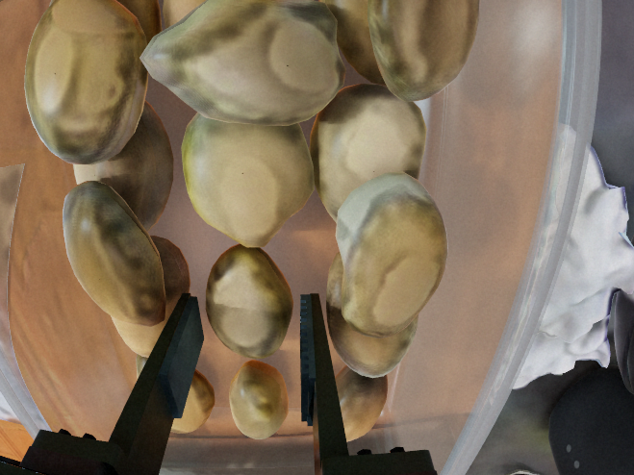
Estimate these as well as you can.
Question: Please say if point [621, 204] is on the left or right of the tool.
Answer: right

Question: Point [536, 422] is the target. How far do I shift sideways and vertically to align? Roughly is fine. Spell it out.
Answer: right twenty-five centimetres, down seventeen centimetres

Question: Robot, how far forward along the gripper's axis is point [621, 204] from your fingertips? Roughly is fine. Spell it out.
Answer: three centimetres

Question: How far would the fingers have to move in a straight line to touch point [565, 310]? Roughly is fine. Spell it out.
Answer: seventeen centimetres

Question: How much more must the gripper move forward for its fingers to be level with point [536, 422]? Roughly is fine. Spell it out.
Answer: five centimetres

